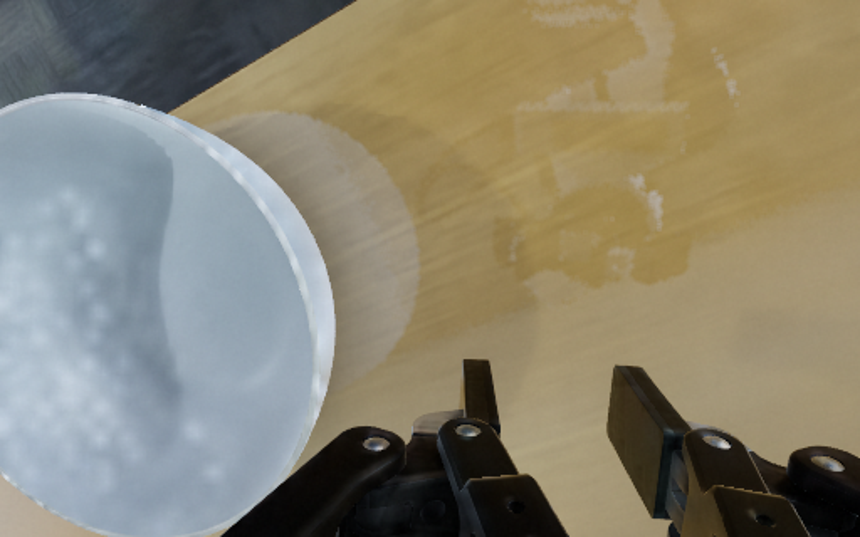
Reaching the spot at pixel <24, 239> means the fingers travel 220 mm left, 26 mm up and 100 mm forward.
In the plane at right angles to the fingers, the tool must move to align with the spot at pixel <294, 435> by 92 mm left and 50 mm down.
Straight-line range from the fingertips to the spot at pixel <83, 351>: 238 mm.
In the gripper's forward direction, the gap from the tips to the spot at pixel <294, 435> measures 64 mm.
